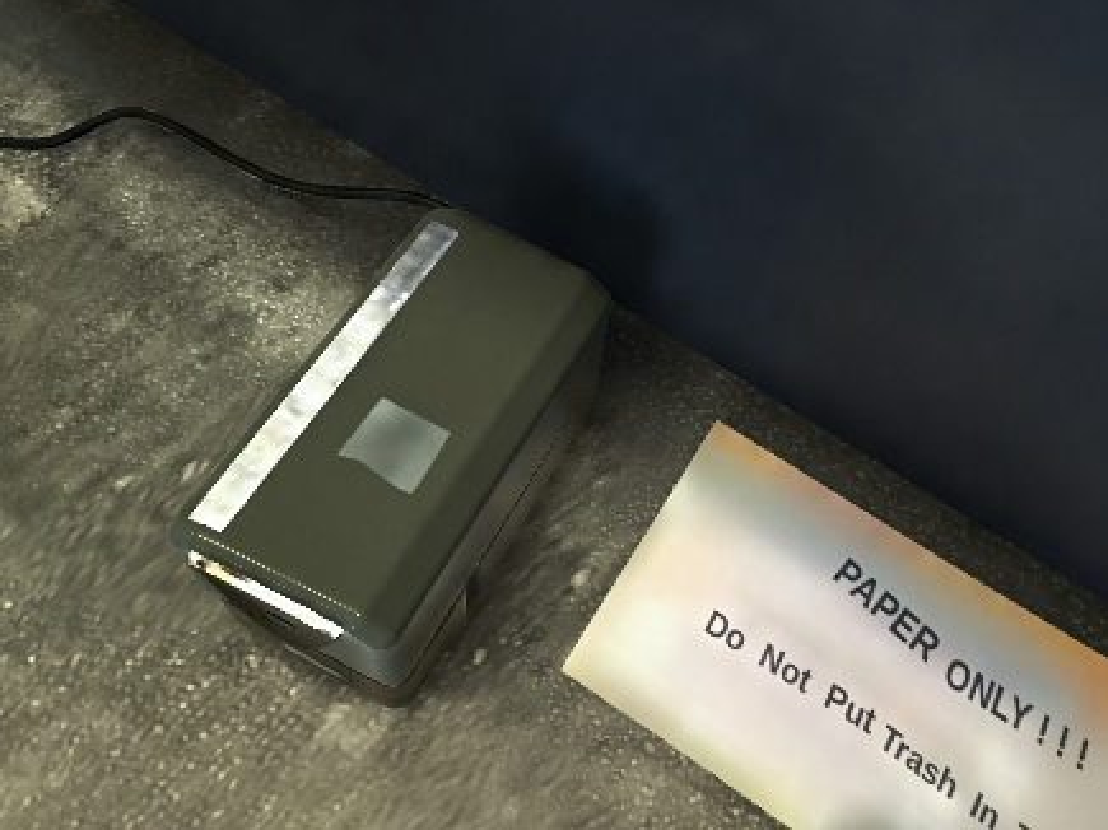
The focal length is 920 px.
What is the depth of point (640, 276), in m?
0.415
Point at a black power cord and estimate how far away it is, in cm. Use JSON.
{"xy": [70, 133], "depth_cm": 43.5}
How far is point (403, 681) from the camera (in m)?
0.316
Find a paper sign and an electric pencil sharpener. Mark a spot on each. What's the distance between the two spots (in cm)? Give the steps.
Paper sign: pixel (1032, 731), depth ≈ 36.4 cm
Electric pencil sharpener: pixel (373, 541), depth ≈ 27.4 cm
Gap in the image plane ≈ 25.4 cm
Depth gap = 36.4 - 27.4 = 9.0 cm
Straight-line distance = √(gap in the image plane² + depth gap²) = √(25.4² + 9.0²) = 26.9 cm
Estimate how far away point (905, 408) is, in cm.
37.7
